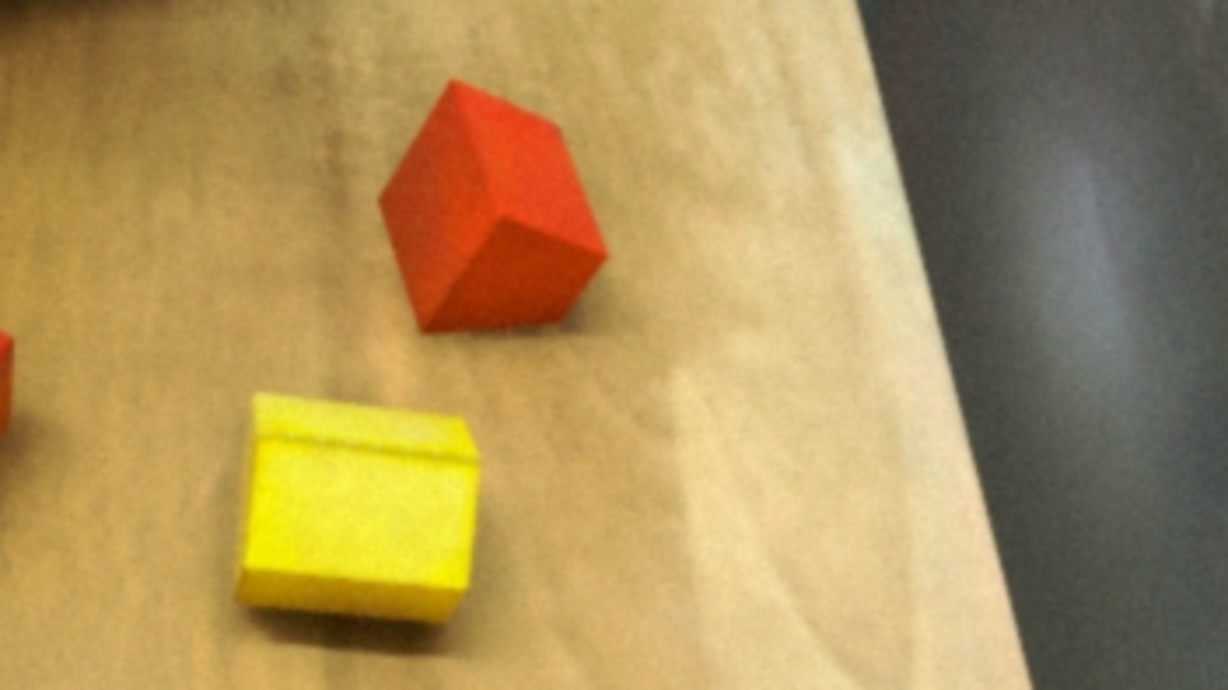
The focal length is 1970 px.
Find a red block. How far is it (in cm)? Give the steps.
Position in the image: (477, 264)
Edges: (447, 85), (524, 325)
Apparent size = √((524 − 447)² + (325 − 85)²) = 252 px
Real size ≈ 5.4 cm
Depth = focal length × real size ÷ apparent size = 1970 × 5.4 ÷ 252 = 42.2 cm
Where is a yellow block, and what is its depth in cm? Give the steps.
Position in the image: (369, 527)
Edges: (238, 497), (475, 519)
Apparent size = √((475 − 238)² + (519 − 497)²) = 238 px
Real size ≈ 4.3 cm
Depth = focal length × real size ÷ apparent size = 1970 × 4.3 ÷ 238 = 35.6 cm
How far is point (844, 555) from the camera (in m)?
0.43
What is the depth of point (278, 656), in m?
0.37
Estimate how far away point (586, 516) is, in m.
0.41
